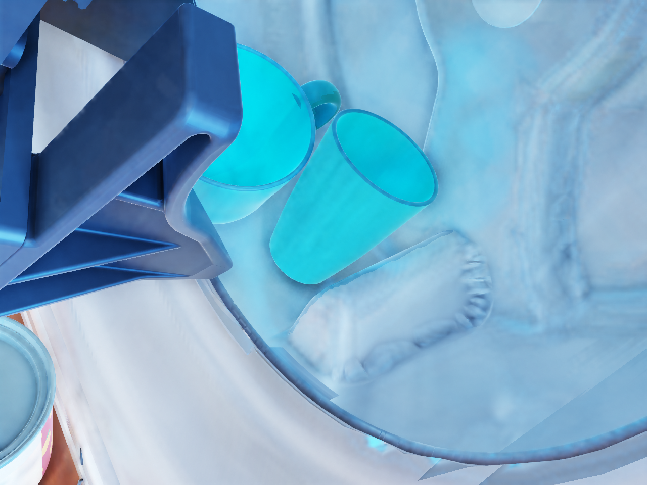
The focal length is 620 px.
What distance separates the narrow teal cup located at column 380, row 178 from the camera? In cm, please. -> 21.1 centimetres
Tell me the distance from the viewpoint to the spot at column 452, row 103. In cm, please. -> 20.0 centimetres
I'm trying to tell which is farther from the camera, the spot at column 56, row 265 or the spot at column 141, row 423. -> The spot at column 141, row 423
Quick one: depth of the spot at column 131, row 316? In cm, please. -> 21.4 centimetres
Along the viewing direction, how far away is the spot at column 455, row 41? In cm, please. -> 19.4 centimetres
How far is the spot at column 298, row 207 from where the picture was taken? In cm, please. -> 19.4 centimetres
